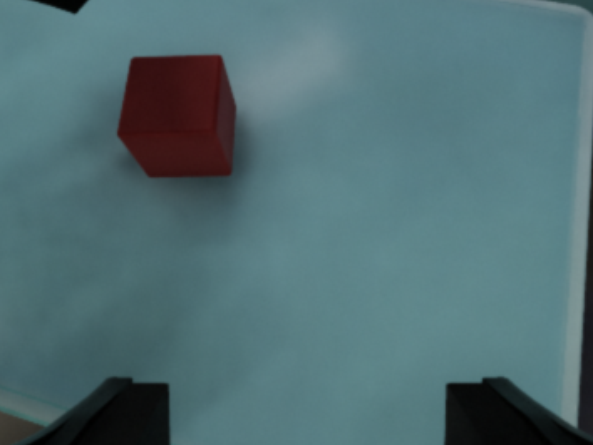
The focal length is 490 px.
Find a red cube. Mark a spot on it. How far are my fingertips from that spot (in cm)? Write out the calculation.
Where the fingertips would meet: at (306, 406), depth ≈ 10.8 cm
Red cube: at (178, 94), depth ≈ 16.8 cm
Forward = object depth − fingertip depth = 16.8 − 10.8 = 6.0 cm
Right of the fingertips ≈ -4.3 cm
Down from the fingertips ≈ -8.1 cm
Distance = √(forward² + right² + down²) = √(6.0² + (-4.3)² + (-8.1)²) = 11.0 cm
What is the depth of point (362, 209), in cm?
18.5
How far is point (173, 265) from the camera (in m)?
0.180
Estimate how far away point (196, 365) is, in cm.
16.6
